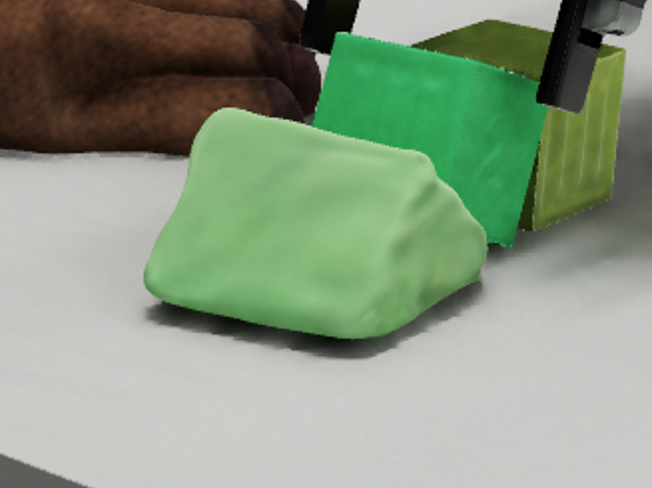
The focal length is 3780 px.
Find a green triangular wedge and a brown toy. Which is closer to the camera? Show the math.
Green triangular wedge: pixel (246, 202), depth ≈ 116.0 cm
Brown toy: pixel (8, 64), depth ≈ 131.9 cm
Compare the depths: 116.0 < 131.9
Answer: green triangular wedge
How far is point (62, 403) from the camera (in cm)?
109.1
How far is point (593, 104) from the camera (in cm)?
127.3
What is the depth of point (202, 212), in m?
1.165
